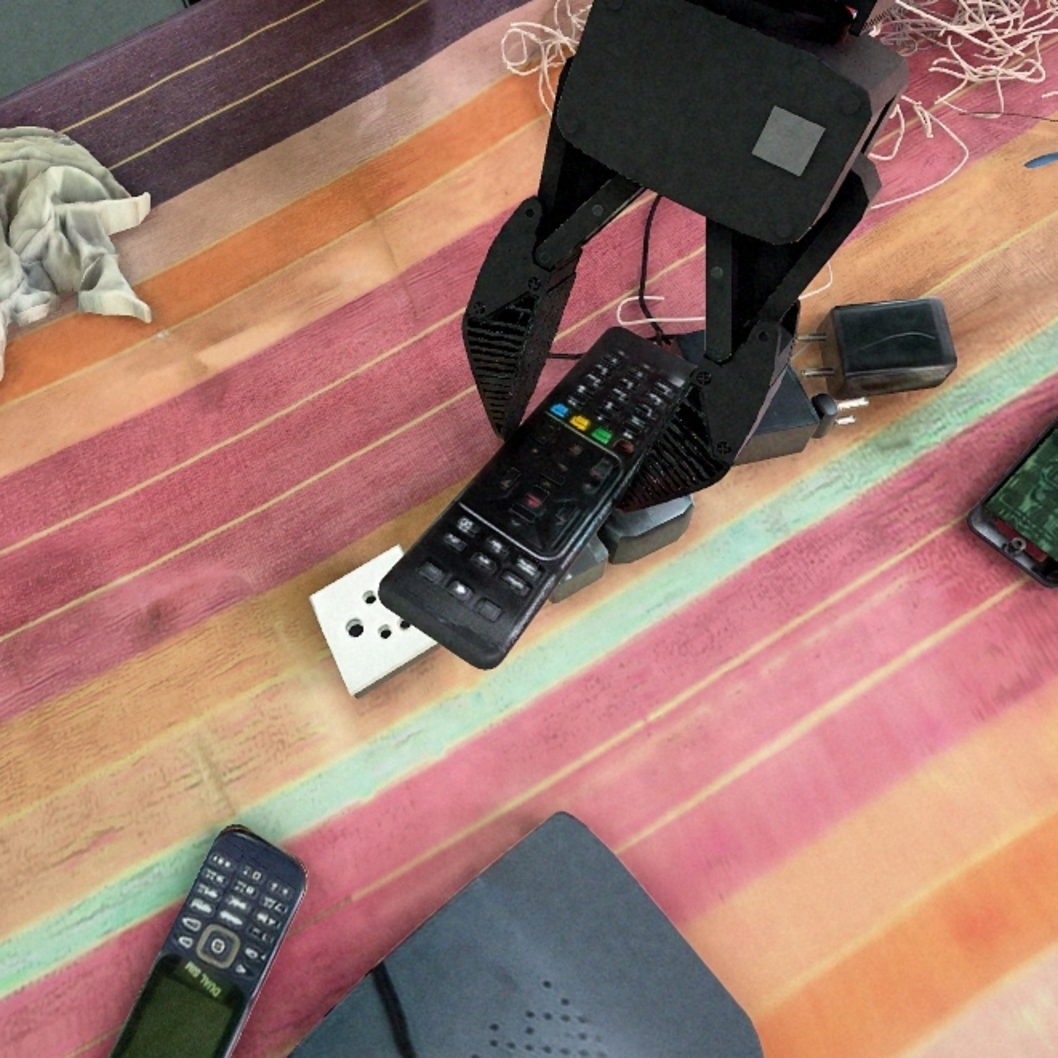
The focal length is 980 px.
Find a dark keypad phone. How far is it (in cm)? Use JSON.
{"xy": [223, 972], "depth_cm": 40.0}
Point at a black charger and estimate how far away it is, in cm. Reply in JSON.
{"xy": [916, 343], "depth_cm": 46.6}
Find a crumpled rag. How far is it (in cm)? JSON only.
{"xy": [15, 199], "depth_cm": 58.4}
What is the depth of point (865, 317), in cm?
47.4
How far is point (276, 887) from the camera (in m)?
0.41
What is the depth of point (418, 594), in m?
0.32
